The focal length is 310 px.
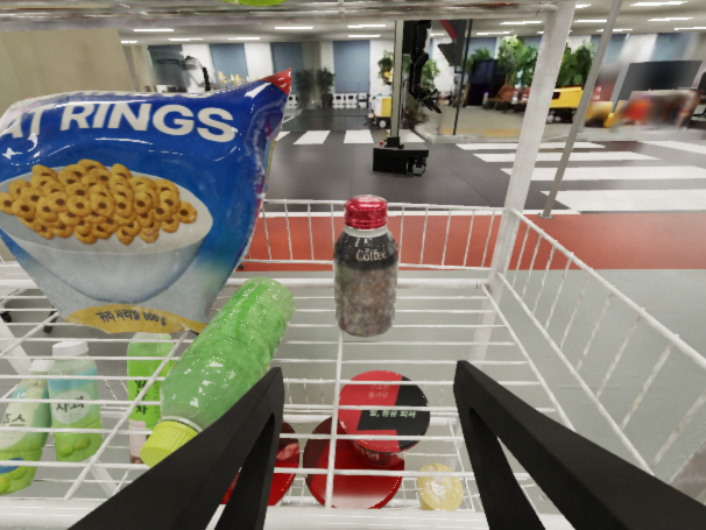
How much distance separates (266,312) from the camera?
0.850 ft

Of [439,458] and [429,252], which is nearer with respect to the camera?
[439,458]

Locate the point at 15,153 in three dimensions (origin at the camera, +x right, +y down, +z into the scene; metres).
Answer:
(-0.274, -0.091, 0.251)

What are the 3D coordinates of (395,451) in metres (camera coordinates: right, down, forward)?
(0.047, 0.206, 0.347)

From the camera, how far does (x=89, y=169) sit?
249 millimetres

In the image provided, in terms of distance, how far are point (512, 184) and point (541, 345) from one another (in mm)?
1090

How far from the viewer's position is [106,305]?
0.967 feet

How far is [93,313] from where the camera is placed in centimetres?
30.2

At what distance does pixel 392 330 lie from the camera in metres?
1.273

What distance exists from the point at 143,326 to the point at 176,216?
0.415 feet

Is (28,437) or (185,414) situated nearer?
(185,414)

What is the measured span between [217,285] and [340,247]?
0.125 meters

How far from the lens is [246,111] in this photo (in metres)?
0.247

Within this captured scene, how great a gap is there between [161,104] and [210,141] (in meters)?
0.048

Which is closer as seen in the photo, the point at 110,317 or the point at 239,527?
the point at 239,527

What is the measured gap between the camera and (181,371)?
198 mm

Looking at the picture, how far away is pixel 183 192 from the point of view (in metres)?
0.253
